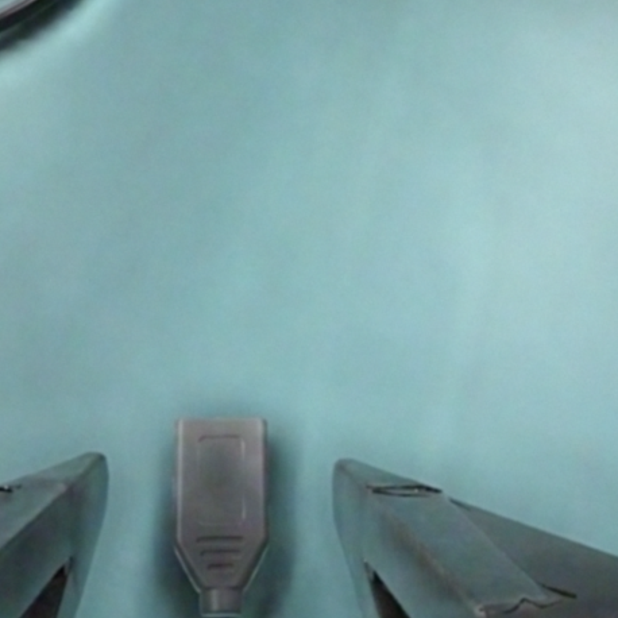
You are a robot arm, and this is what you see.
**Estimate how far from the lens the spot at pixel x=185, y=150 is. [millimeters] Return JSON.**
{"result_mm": 212}

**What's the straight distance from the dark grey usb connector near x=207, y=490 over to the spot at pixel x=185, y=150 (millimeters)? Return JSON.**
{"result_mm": 80}

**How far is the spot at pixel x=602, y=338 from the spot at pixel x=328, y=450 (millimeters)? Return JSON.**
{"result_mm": 63}

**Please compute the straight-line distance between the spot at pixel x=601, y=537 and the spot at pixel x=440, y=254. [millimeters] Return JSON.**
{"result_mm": 65}

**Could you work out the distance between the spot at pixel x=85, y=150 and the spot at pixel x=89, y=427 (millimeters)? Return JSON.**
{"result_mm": 64}

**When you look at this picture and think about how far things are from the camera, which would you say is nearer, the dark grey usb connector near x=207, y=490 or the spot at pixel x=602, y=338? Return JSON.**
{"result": "dark grey usb connector near x=207, y=490"}

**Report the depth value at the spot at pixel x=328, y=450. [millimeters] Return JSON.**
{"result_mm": 187}

